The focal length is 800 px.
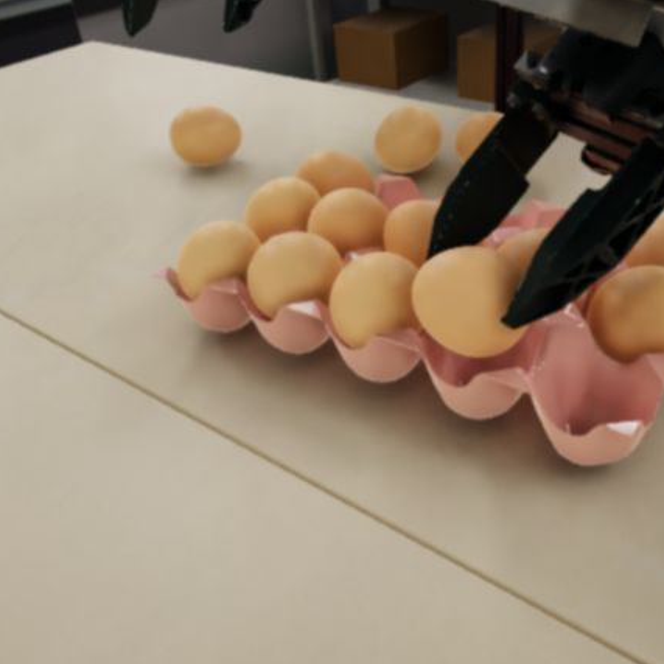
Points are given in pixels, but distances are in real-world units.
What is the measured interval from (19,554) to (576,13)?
0.857 ft

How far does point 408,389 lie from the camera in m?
0.355

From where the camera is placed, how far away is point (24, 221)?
552 mm

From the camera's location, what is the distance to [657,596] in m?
0.251

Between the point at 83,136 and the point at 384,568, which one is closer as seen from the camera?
the point at 384,568

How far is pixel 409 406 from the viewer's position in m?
0.345

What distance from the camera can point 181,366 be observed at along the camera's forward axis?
1.276 ft

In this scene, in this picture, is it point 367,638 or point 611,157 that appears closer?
point 367,638

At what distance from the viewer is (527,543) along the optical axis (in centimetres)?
27.5

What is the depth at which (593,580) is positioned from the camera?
259 mm

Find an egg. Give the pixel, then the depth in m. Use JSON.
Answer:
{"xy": [451, 313], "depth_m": 0.285}

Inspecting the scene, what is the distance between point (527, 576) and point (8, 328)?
0.993 feet

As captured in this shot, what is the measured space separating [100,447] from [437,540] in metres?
0.151

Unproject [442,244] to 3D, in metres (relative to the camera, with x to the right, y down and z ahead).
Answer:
(0.043, -0.034, 0.308)

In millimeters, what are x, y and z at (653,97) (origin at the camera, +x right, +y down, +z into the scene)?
(106, -77, 260)

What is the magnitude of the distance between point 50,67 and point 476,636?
2.718ft

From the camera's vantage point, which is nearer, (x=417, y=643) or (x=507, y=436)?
(x=417, y=643)

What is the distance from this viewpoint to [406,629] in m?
0.252
